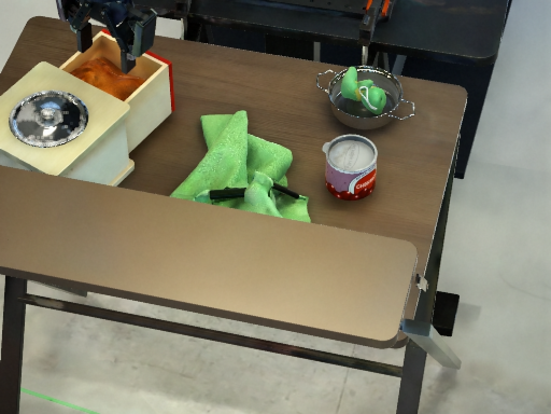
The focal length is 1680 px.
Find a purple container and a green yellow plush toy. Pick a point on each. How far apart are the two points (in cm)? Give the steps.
Purple container: pixel (353, 188), depth ≈ 213.0 cm
Green yellow plush toy: pixel (370, 96), depth ≈ 221.8 cm
Offset in the image plane ≈ 12.4 cm
Depth offset = 221.8 - 213.0 = 8.8 cm
Total distance = √(offset in the image plane² + depth offset²) = √(12.4² + 8.8²) = 15.2 cm
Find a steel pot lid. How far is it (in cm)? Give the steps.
Position in the image: (43, 108)
Opposite edges: (8, 119), (87, 119)
Apparent size = 87 - 8 = 79 px
Real size ≈ 9.9 cm
Distance = focal length × real size / apparent size = 1680 × 9.9 / 79 = 210.5 cm
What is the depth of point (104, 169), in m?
2.132
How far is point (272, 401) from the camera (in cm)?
280.6
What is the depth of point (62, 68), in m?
2.173
